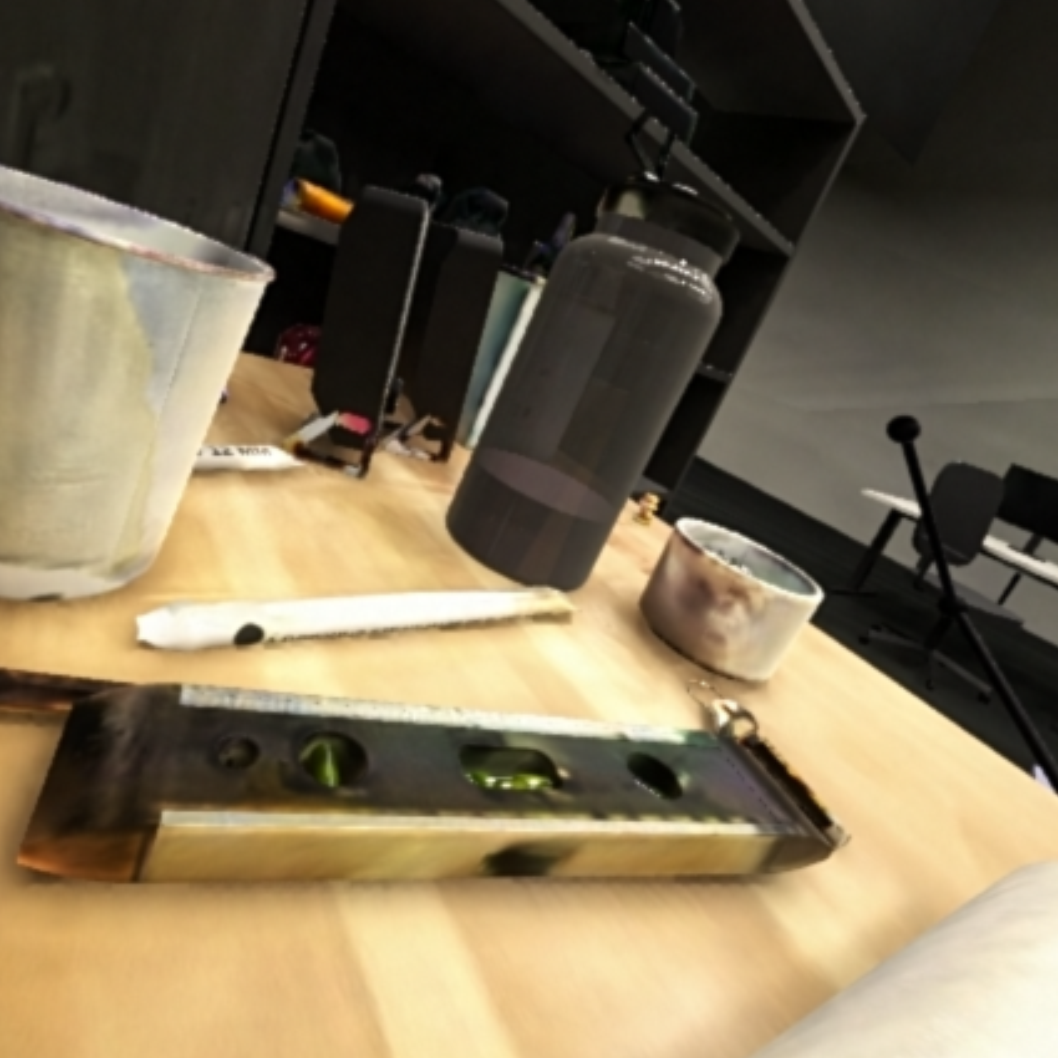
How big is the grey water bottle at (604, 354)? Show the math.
Physical size ≈ 18.9 cm
Endpoints: (496, 572), (668, 229)
Apparent size = √((668 - 496)² + (572 - 229)²) = 384 px
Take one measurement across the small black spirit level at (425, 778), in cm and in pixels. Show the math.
Physical size ≈ 4.5 cm
Endpoints: (425, 705), (425, 878)
Apparent size = 878 - 705 = 173 px
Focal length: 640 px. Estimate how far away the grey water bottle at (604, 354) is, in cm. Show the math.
Depth = focal length · physical size / apparent size = 640 · 18.9 / 384 = 31.5 cm
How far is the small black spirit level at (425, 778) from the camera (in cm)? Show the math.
Depth = focal length · physical size / apparent size = 640 · 4.5 / 173 = 16.6 cm
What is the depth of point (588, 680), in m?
0.278
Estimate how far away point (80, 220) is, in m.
0.234
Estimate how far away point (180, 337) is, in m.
0.181
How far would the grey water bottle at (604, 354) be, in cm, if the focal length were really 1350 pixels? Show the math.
Depth = focal length · physical size / apparent size = 1350 · 18.9 / 384 = 66.4 cm
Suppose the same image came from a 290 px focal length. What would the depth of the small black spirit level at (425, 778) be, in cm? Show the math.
Depth = focal length · physical size / apparent size = 290 · 4.5 / 173 = 7.5 cm
